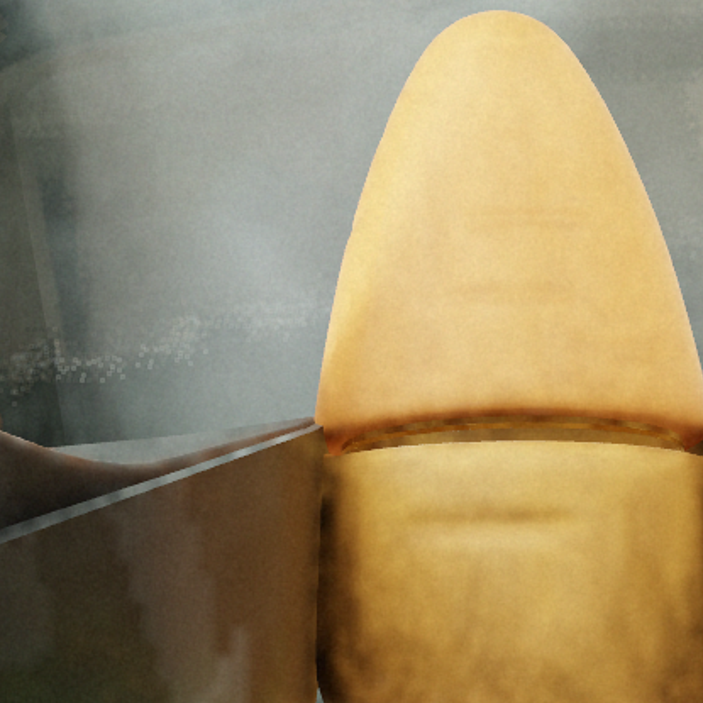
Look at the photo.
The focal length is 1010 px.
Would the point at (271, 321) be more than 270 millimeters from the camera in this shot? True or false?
False.
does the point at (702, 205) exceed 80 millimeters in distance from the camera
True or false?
True.
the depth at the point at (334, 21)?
The depth is 157 millimeters.
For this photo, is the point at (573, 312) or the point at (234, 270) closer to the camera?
the point at (573, 312)
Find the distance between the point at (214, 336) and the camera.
156 millimeters from the camera.
